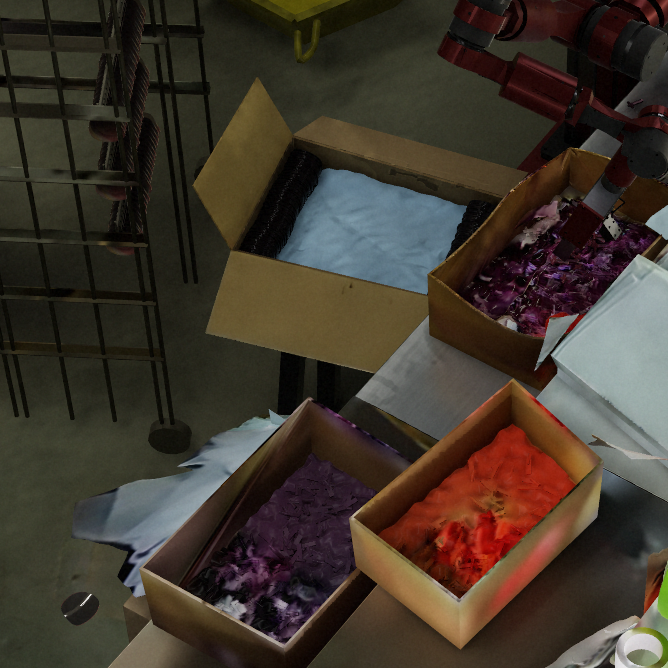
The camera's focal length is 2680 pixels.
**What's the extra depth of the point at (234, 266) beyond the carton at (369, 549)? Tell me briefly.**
About 2.6 feet further away.

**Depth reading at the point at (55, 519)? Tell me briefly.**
Roughly 16.2 feet from the viewpoint.

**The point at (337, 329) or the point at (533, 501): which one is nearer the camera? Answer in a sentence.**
It looks like the point at (533, 501) is nearer.

